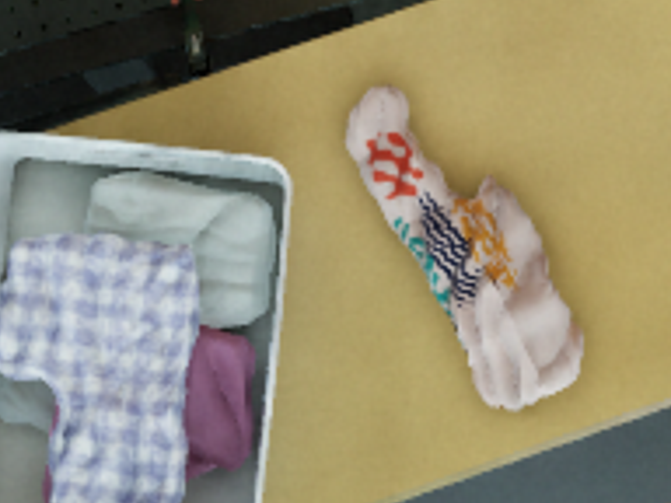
<question>how far away is the magenta pink cloth located at (225, 382) from the purple checkered cloth located at (68, 323)</question>
<answer>Roughly 0.16 m.</answer>
<question>Tell me the distance from the camera to the purple checkered cloth located at (68, 323).</question>
<answer>It's roughly 1.99 m from the lens.</answer>
<question>Depth reading at the pale pink patterned cloth located at (494, 309)?</question>
<answer>Approximately 2.04 m.</answer>
